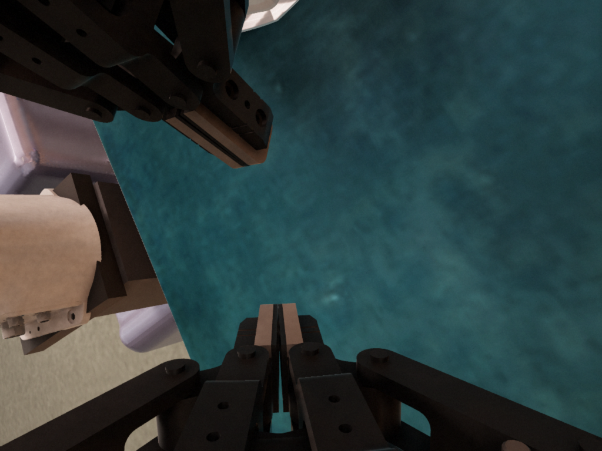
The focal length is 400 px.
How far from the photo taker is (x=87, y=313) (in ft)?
1.579

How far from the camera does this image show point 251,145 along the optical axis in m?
0.147

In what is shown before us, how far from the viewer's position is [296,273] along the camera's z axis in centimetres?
36.3

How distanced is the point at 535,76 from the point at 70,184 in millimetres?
507

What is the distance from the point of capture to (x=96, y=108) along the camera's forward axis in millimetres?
131

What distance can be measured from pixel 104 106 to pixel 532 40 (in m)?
0.281

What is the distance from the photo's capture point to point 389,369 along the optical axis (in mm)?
101

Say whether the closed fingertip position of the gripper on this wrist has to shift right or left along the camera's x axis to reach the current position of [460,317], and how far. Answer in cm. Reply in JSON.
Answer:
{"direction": "right", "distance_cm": 12.6}

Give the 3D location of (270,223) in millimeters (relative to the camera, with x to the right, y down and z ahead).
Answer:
(-29, -2, 379)

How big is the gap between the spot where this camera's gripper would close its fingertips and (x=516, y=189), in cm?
21.4

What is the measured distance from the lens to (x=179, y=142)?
0.441 m

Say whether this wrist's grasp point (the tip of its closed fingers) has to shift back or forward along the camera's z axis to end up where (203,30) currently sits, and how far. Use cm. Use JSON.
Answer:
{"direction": "back", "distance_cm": 5.7}

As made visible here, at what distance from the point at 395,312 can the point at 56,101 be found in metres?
0.267

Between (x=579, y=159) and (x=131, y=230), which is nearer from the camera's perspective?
(x=579, y=159)

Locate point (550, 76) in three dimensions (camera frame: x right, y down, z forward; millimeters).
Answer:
(168, -101, 269)

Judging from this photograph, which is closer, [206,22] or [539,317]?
[206,22]

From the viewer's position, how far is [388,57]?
0.325 m

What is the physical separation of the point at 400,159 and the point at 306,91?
4.34 inches

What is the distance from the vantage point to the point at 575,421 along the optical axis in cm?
25.8

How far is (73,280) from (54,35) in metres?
0.420

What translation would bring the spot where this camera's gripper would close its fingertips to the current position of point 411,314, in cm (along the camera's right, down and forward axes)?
(9.5, 2.8, 16.2)

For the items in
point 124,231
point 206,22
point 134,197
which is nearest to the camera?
point 206,22

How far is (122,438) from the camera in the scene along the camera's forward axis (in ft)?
0.278

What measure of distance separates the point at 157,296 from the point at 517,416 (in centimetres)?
59.8

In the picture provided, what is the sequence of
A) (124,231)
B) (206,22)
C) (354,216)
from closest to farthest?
(206,22) < (354,216) < (124,231)

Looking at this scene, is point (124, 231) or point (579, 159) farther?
point (124, 231)

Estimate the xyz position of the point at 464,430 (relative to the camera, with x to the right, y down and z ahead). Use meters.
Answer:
(0.034, 0.043, 0.083)
